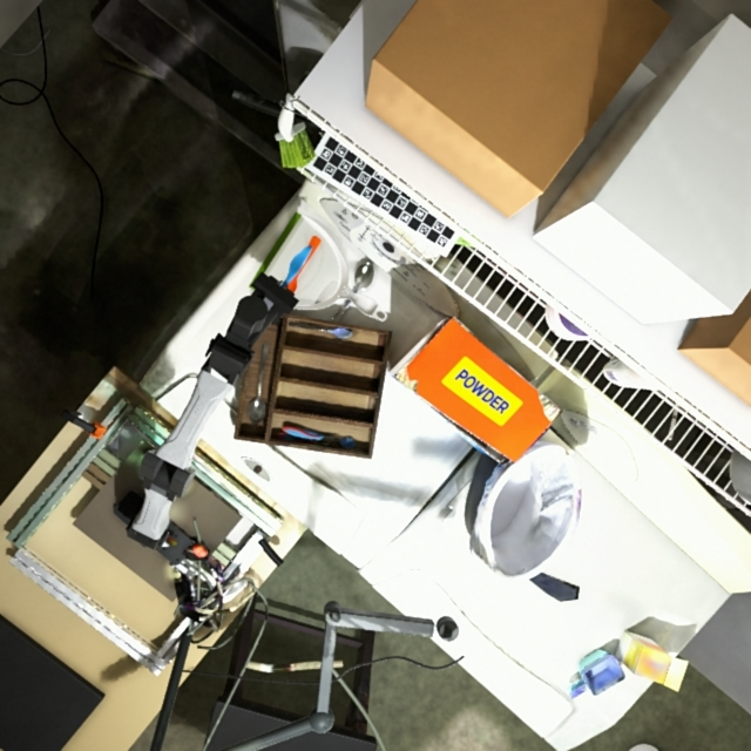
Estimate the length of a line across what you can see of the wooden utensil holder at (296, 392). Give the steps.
Real size ≈ 29.2 cm
Opposite edges: (302, 449), (322, 320)
Size in pixels = √((322 - 302)² + (449 - 320)²) = 131 px
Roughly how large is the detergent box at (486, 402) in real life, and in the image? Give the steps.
Real size ≈ 30.0 cm
Opposite edges: (417, 342), (535, 444)
Size in pixels = √((535 - 417)² + (444 - 342)²) = 156 px
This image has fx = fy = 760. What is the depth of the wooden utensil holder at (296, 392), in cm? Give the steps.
Depth = focal length · real size / size in pixels = 760 · 29.2 / 131 = 169.4 cm
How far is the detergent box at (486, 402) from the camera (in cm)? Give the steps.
Depth = focal length · real size / size in pixels = 760 · 30.0 / 156 = 146.2 cm
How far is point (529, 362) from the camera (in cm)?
167.2
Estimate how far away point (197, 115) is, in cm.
262.1
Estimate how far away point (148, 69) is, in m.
2.57
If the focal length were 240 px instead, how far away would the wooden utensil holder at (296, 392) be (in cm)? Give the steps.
Depth = focal length · real size / size in pixels = 240 · 29.2 / 131 = 53.5 cm
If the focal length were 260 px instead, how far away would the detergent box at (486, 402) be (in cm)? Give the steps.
Depth = focal length · real size / size in pixels = 260 · 30.0 / 156 = 50.0 cm
